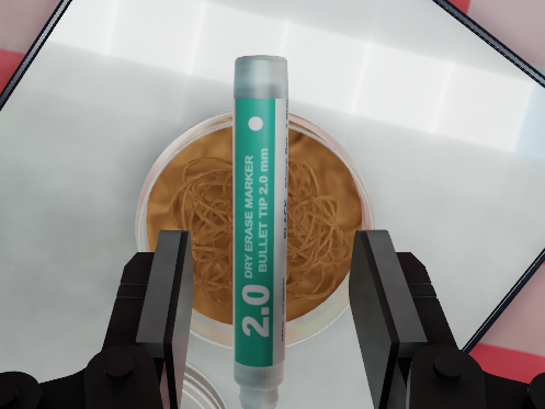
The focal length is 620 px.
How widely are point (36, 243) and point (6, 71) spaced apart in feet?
0.240

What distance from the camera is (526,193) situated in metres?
0.268

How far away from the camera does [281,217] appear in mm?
182

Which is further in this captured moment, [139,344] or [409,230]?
[409,230]

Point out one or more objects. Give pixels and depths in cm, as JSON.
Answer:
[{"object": "green marker", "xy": [260, 259], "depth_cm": 18.1}]

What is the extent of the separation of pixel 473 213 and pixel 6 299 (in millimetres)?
204

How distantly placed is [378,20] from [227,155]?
90 mm

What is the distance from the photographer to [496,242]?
10.66 inches

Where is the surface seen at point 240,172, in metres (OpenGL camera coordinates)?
(-0.009, 0.009, -0.179)

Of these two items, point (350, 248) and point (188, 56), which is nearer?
point (350, 248)

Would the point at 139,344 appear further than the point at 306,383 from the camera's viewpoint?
No

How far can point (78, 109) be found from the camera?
0.828 feet

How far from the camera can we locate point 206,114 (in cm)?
25.6

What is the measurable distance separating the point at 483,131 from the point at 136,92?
0.144 m

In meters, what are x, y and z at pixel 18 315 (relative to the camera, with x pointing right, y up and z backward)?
(-0.111, -0.048, -0.265)

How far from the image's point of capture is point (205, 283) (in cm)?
21.8

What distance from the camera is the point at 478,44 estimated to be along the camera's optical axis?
10.12 inches

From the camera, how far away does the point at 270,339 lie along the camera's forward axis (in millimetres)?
186
